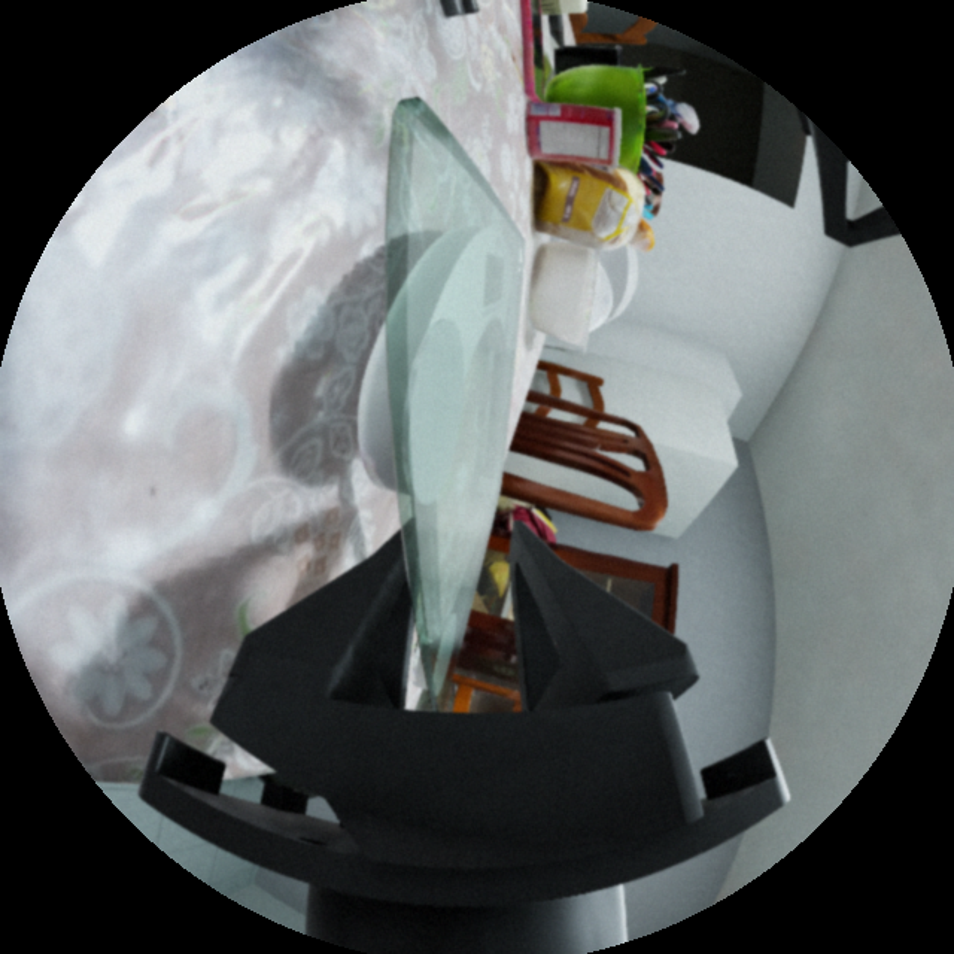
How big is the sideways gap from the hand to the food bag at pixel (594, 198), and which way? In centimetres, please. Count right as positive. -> +13.9
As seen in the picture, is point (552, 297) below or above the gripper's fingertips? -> above
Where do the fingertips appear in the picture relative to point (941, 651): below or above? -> above
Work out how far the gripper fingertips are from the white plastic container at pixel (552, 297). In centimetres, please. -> 38.5
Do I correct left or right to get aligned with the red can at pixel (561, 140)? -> right
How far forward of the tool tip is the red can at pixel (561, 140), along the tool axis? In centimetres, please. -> 27.4
